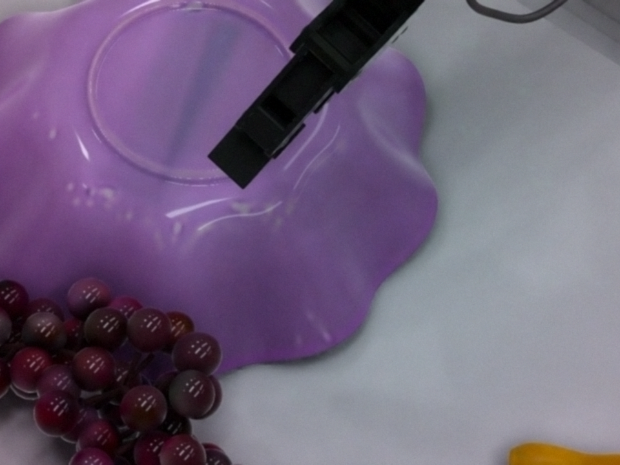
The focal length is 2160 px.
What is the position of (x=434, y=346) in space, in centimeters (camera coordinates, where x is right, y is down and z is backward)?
(5.4, 4.9, -93.5)

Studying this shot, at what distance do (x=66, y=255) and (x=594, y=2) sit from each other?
0.74 m

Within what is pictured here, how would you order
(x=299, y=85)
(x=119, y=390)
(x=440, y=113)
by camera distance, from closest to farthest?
(x=299, y=85) → (x=119, y=390) → (x=440, y=113)

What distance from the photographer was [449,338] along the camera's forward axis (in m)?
0.94

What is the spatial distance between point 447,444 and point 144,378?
0.430 feet

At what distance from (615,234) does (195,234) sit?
0.657 feet

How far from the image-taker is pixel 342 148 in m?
0.91

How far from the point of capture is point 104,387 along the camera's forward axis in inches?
33.80

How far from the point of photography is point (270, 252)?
89.9cm

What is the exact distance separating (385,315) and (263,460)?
87mm

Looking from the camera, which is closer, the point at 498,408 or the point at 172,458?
the point at 172,458

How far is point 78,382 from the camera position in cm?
85.5

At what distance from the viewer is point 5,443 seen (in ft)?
2.95

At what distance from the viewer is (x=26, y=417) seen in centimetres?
90.6

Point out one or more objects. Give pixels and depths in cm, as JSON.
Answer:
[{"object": "dark red grapes", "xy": [6, 360], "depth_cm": 88.3}]

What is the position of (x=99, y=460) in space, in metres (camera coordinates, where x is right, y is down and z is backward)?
(-0.082, 0.089, -0.842)

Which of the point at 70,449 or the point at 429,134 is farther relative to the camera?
the point at 429,134

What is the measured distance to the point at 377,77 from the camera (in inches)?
37.67
